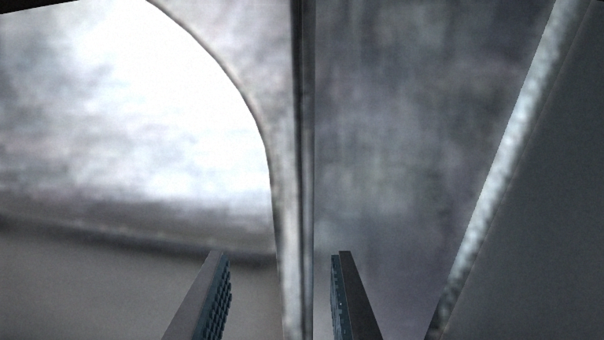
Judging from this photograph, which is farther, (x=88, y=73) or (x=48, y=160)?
(x=48, y=160)

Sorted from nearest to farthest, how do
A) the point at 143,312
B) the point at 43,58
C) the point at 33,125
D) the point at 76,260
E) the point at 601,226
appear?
the point at 601,226 < the point at 43,58 < the point at 33,125 < the point at 143,312 < the point at 76,260

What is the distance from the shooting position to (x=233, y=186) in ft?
0.82

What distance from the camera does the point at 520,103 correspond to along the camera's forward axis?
18.2cm

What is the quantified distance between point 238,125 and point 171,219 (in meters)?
0.11

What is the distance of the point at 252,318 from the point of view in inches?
10.32

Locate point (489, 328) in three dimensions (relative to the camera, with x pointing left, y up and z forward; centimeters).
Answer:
(-10.6, -9.0, 22.1)

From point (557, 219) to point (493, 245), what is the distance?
0.07 m

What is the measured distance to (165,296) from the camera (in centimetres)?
27.9

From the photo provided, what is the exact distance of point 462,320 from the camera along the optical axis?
0.900 ft

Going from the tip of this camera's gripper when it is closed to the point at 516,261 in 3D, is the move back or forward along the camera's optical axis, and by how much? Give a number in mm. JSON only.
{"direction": "forward", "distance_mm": 37}

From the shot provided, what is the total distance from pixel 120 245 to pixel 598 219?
0.989ft

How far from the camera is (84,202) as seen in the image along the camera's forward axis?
290 millimetres

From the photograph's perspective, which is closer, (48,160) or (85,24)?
(85,24)

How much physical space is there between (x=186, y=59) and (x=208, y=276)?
11.3 cm

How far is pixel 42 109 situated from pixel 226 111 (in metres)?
0.12

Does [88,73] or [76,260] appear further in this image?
[76,260]

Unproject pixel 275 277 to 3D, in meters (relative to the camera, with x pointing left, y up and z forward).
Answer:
(0.019, -0.076, 0.276)

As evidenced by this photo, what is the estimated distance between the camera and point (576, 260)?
0.467 feet

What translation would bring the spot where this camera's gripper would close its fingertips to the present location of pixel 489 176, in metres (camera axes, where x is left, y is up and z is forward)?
(-0.111, 0.040, 0.055)

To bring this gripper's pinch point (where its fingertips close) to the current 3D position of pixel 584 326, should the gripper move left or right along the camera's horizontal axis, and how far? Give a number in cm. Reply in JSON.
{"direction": "right", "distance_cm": 10.5}

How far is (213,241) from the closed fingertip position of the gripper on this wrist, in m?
0.14

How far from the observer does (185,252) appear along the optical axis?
0.30m

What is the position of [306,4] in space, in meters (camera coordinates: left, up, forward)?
(-0.001, 0.034, 0.080)

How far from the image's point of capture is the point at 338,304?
0.13m

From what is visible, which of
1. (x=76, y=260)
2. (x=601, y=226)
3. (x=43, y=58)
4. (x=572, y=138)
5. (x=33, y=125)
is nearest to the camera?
(x=601, y=226)

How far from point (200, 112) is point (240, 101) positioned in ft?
0.08
